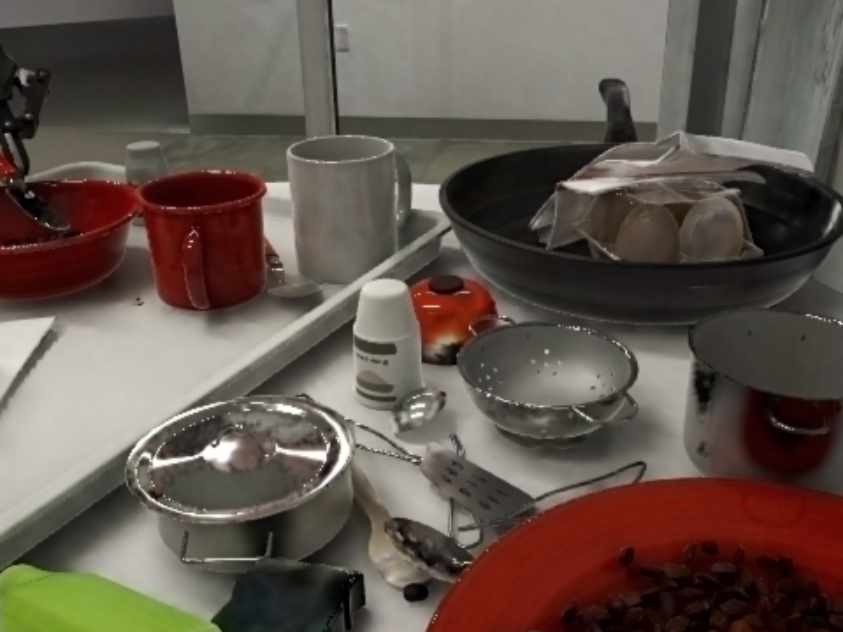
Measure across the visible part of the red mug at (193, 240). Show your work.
Actual span: about 7.9 cm
Opposite edges: (147, 240), (263, 240)
Span in the image = 263 - 147 = 116 px
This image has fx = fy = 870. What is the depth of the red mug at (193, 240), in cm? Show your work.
Distance = focal length * actual span / span in the image = 870 * 7.9 / 116 = 59.2 cm
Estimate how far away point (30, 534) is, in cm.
38.6
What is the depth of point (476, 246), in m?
0.62
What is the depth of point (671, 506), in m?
0.38
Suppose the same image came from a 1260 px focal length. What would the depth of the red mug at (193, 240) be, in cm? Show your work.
Distance = focal length * actual span / span in the image = 1260 * 7.9 / 116 = 85.8 cm
